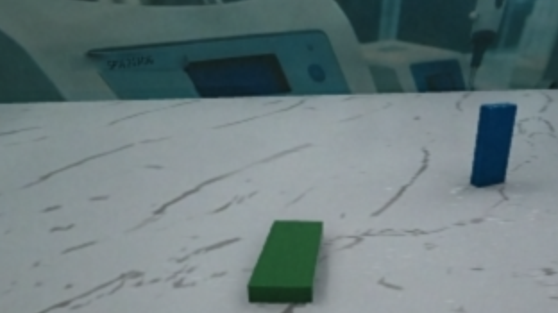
depth of the green domino at [297, 247]
No need to be exact.
Answer:
Approx. 6 inches.
What is the depth value of the blue domino at [498, 115]? No need to be exact.
Answer:
Approx. 7 inches.
depth from camera for the spot at pixel [478, 65]
No need to be exact.
Answer:
Approx. 26 inches.
Give me the range from the camera to the spot at pixel [6, 167]. No need to be exact.
Answer:
Approx. 11 inches.
What's the depth of the spot at pixel [228, 245] in this frame? No need to be exact.
Answer:
Approx. 7 inches.
How much farther from the viewer is the spot at pixel [363, 118] than the spot at pixel [351, 177]? No need to be exact.
Answer:
Approx. 5 inches.
Which sits further from the lens, the spot at pixel [410, 270] or the spot at pixel [335, 233]?
Answer:
The spot at pixel [335, 233].
